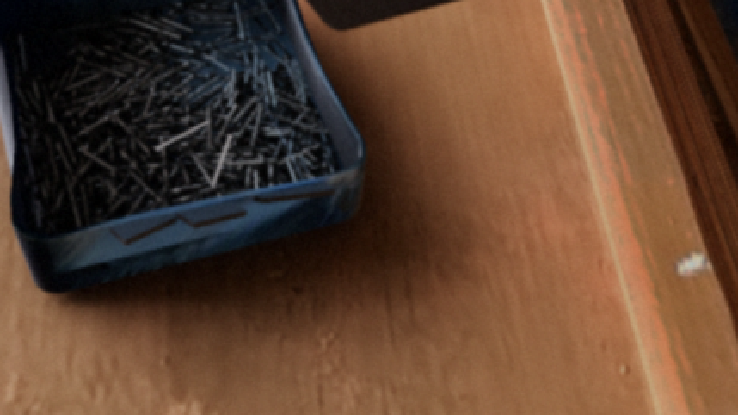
- the blue nail tray located at (2, 18) distance from lens: 31.4 centimetres.
- depth to the spot at (26, 173): 29.2 centimetres.
- the spot at (329, 197) / the blue nail tray located at (2, 18) distance: 13.3 centimetres.
- Euclidean distance the spot at (688, 288) to the spot at (315, 150): 13.5 centimetres.
